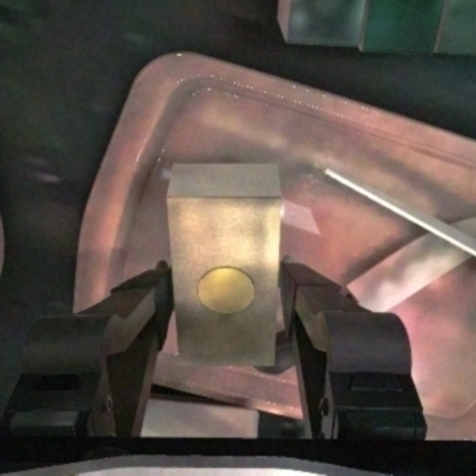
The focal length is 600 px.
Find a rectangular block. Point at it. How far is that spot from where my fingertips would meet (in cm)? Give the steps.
Where the fingertips would meet: pixel (226, 276), depth ~ 22.0 cm
Rectangular block: pixel (214, 236), depth ~ 18.8 cm
Forward = object depth - fingertip depth = 18.8 - 22.0 = -3.2 cm
Right of the fingertips ~ -0.3 cm
Down from the fingertips ~ -1.4 cm
Total distance = sqrt(forward**2 + right**2 + down**2) = sqrt((-3.2)**2 + (-0.3)**2 + (-1.4)**2) = 3.5 cm
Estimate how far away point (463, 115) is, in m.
0.225
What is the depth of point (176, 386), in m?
0.277
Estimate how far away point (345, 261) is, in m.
0.255
